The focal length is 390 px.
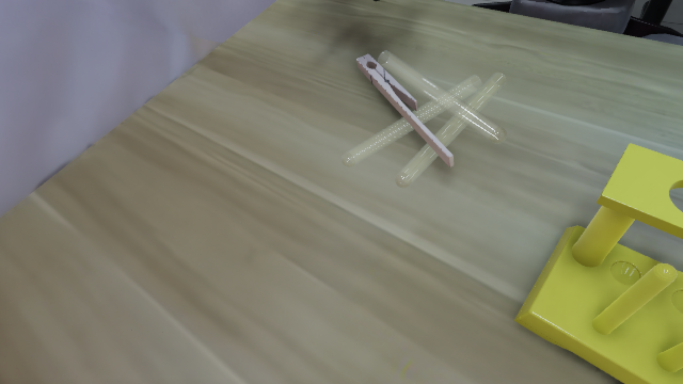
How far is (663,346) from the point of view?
208mm

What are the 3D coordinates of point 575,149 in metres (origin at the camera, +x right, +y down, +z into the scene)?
(0.186, -0.033, 0.309)

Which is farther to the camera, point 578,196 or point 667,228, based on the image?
point 578,196

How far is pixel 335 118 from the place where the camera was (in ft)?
1.235

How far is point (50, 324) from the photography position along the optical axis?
0.971 feet

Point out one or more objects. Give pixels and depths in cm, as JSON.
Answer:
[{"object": "clear test tube", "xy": [477, 123], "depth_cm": 30.8}, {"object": "wooden test tube holder", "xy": [379, 73], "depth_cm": 38.1}, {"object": "yellow test tube rack", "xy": [626, 321], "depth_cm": 21.8}]

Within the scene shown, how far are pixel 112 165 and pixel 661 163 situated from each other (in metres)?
0.433

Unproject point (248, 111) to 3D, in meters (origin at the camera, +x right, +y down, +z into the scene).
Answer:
(-0.097, -0.084, 0.405)

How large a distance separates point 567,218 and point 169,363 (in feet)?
0.962

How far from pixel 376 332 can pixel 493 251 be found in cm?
9.9

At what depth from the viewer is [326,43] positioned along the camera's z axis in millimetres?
454

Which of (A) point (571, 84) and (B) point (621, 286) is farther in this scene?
(A) point (571, 84)

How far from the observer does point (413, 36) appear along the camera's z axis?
433 millimetres

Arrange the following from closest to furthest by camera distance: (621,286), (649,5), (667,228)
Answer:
(667,228)
(621,286)
(649,5)

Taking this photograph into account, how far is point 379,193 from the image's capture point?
316mm

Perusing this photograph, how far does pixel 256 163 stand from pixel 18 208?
239mm

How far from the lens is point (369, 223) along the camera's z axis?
30.1cm

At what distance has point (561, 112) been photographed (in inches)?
13.14
